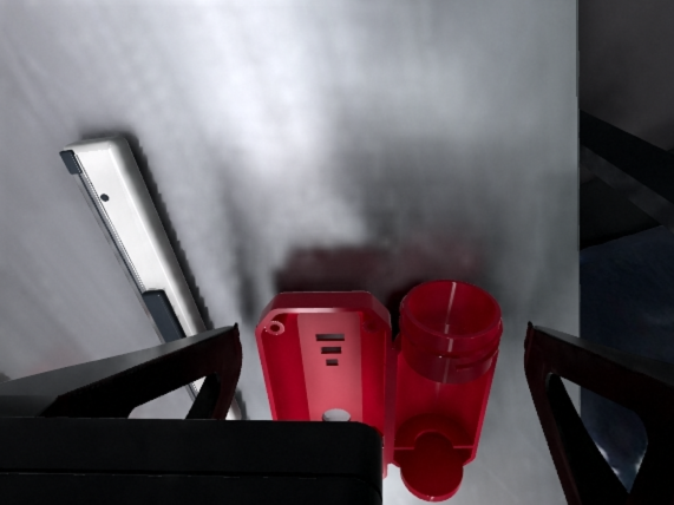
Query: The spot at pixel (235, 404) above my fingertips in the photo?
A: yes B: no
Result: B
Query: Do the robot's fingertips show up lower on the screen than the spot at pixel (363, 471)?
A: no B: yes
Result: A
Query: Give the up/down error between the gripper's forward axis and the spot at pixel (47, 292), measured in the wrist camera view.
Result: up by 14 mm
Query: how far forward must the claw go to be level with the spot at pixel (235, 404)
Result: 13 mm
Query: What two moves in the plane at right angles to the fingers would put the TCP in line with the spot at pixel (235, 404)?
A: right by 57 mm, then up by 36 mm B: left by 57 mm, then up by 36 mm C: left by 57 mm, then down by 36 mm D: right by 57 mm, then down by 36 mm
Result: C
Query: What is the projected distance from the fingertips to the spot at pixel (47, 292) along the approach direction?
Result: 10 mm
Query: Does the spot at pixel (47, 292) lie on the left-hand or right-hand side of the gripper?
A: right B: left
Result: B
